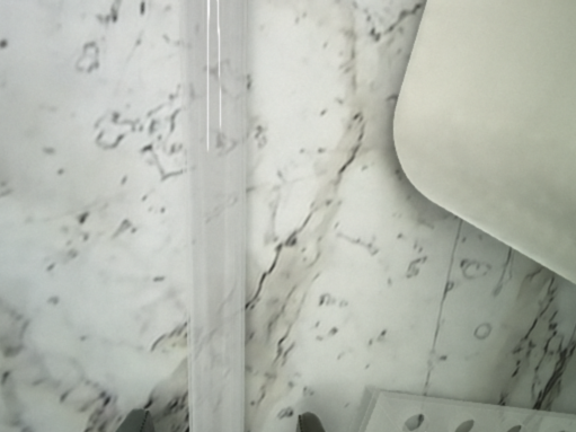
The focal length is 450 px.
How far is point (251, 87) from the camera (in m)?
0.105
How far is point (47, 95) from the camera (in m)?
0.098
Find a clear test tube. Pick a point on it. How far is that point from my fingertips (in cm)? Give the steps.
Where the fingertips would meet: pixel (222, 421), depth ≈ 11.5 cm
Clear test tube: pixel (218, 292), depth ≈ 10.3 cm
Forward = object depth − fingertip depth = 10.3 − 11.5 = -1.2 cm
Right of the fingertips ≈ -0.1 cm
Down from the fingertips ≈ -3.5 cm
Straight-line distance = √(forward² + right² + down²) = √((-1.2)² + (-0.1)² + (-3.5)²) = 3.7 cm
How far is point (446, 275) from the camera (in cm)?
13.1
